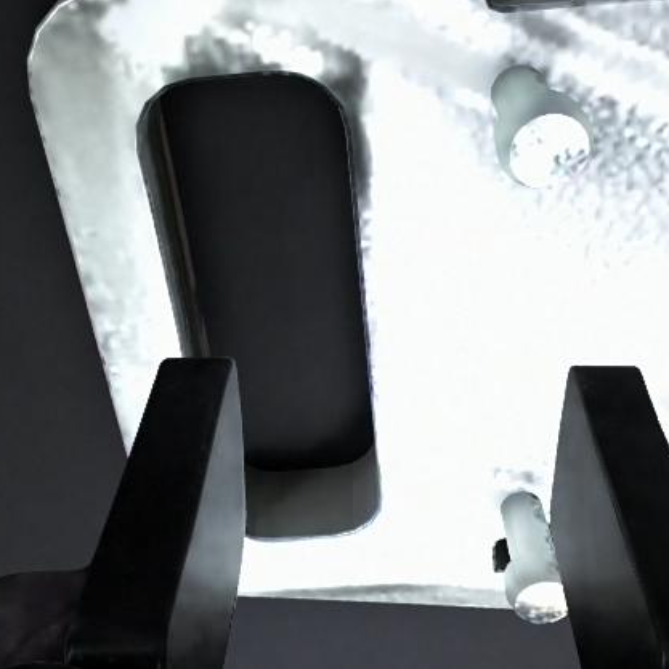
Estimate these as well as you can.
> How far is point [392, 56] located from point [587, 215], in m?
0.039 metres
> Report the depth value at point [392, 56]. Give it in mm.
133 millimetres
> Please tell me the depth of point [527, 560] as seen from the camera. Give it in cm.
15.9 centimetres
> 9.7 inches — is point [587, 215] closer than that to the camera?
yes
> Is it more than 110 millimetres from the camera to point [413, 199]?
yes
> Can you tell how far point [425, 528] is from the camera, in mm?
181 millimetres
